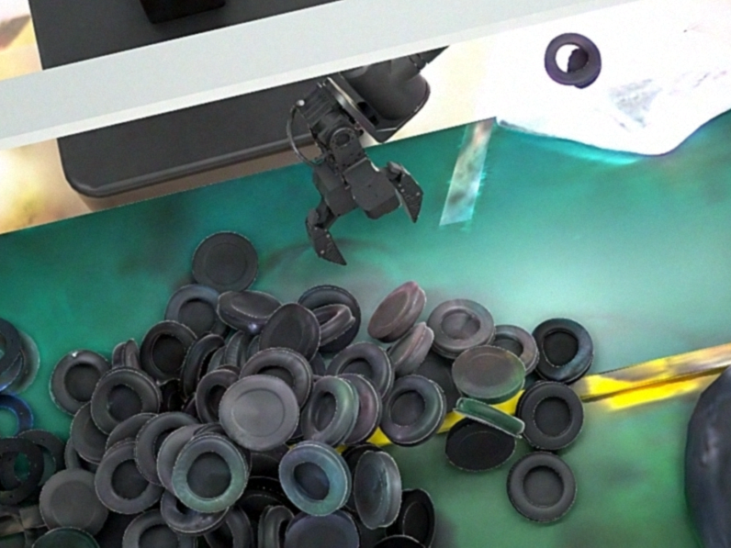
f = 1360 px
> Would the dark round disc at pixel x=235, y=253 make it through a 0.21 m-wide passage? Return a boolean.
True
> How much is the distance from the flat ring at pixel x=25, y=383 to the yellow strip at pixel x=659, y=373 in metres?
0.89 m.
